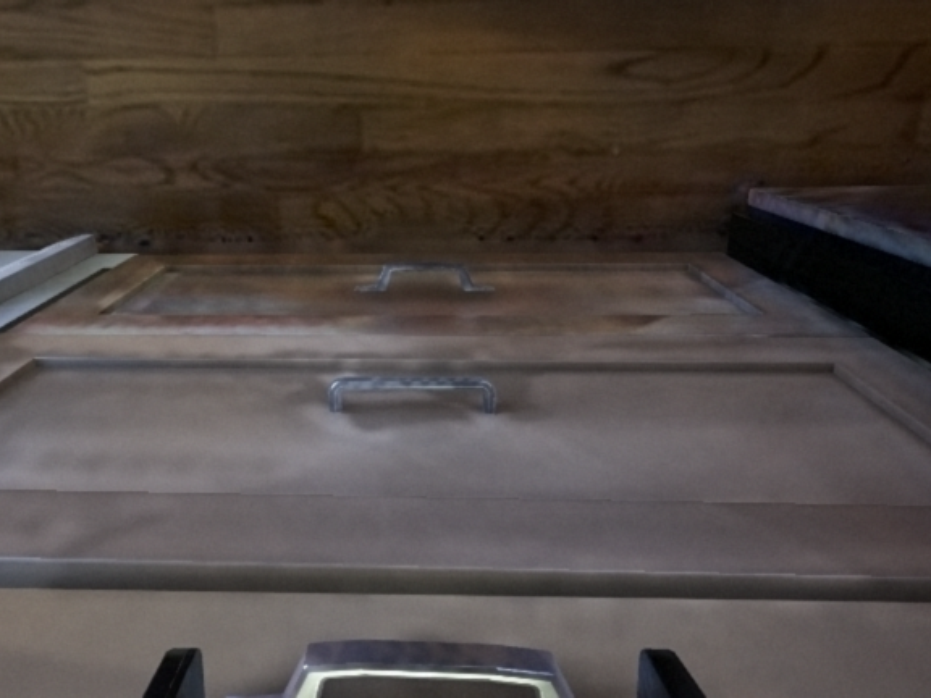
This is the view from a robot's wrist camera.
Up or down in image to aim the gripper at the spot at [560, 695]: down
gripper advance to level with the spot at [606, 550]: 6 inches
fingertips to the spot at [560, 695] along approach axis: 2 inches
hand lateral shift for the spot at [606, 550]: right by 3 inches
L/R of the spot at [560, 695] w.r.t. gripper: right
